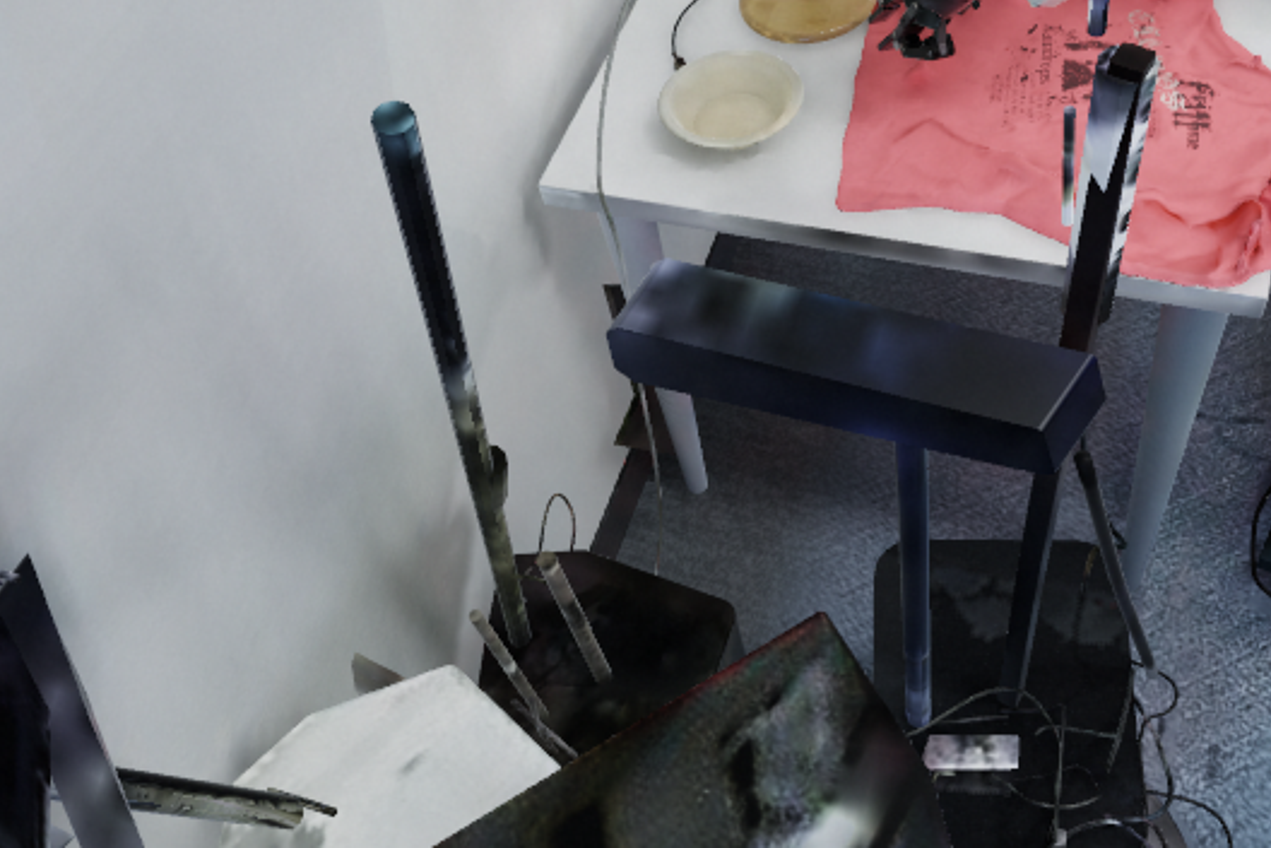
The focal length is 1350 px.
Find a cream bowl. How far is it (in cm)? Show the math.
Pixel: (730, 107)
Edges: (660, 98), (804, 98)
Apparent size = 804 - 660 = 144 px
True size ≈ 16.0 cm
Depth = focal length × true size / apparent size = 1350 × 16.0 / 144 = 150.0 cm
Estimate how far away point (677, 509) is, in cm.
208.8
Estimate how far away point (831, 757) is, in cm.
88.4
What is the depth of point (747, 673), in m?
0.928
